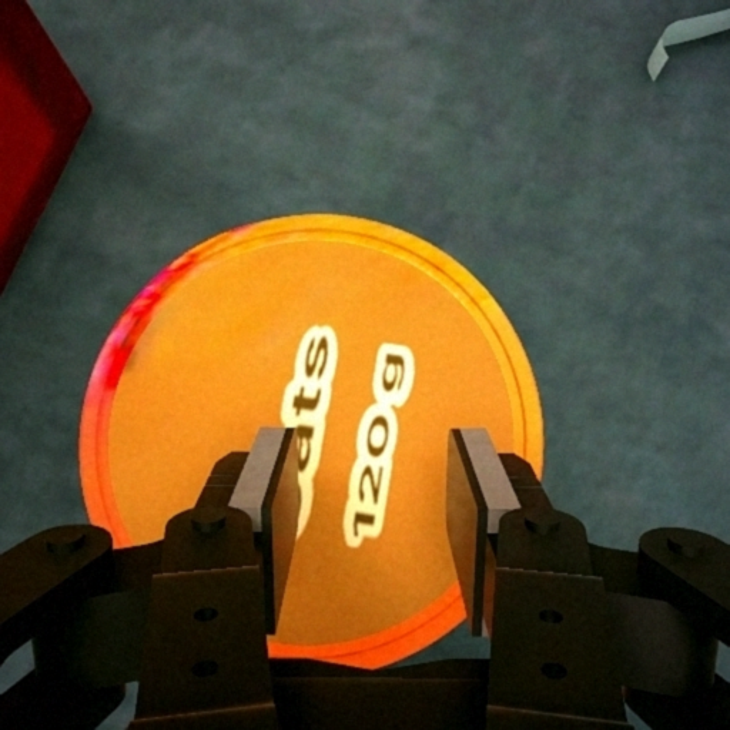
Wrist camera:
Query: Say the depth of the curled strip at (690, 24). Roughly is fine.
Result: It's roughly 0.33 m from the lens.
Query: Say the depth of the point at (294, 385). Roughly is fine.
Result: It's roughly 0.19 m from the lens.
Query: Say the depth of the point at (375, 650). Roughly is fine.
Result: It's roughly 0.18 m from the lens.
